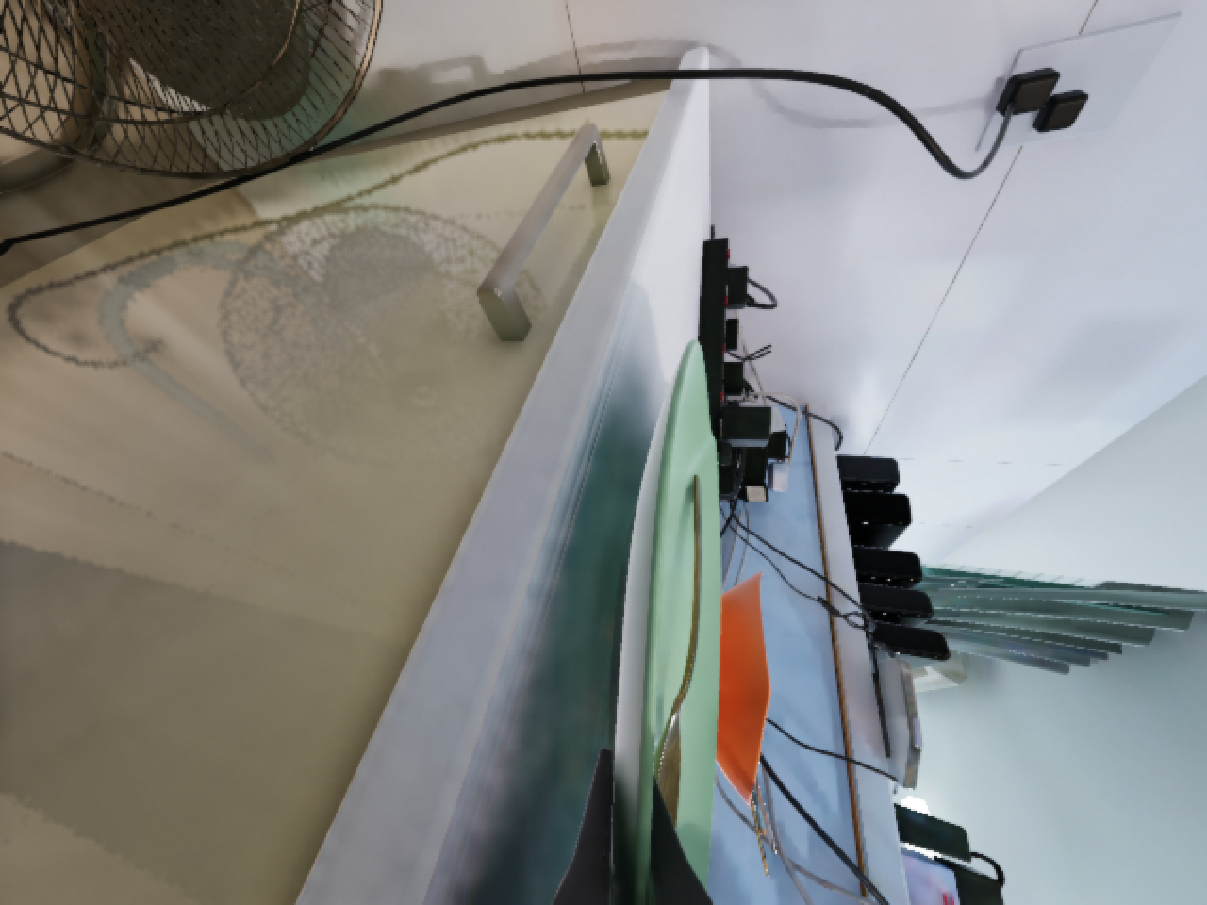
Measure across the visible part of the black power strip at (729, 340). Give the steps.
Physical size ≈ 24.9 cm
Endpoints: (715, 239), (744, 446)
Apparent size = sqrt((744 - 715)^2 + (446 - 239)^2) = 209 px
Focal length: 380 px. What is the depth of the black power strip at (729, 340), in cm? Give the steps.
Depth = focal length * physical size / apparent size = 380 * 24.9 / 209 = 45.3 cm
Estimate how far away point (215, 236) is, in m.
0.387
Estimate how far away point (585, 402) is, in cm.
12.4
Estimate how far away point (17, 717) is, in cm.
10.6
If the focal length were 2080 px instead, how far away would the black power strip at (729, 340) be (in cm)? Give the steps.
Depth = focal length * physical size / apparent size = 2080 * 24.9 / 209 = 247.8 cm
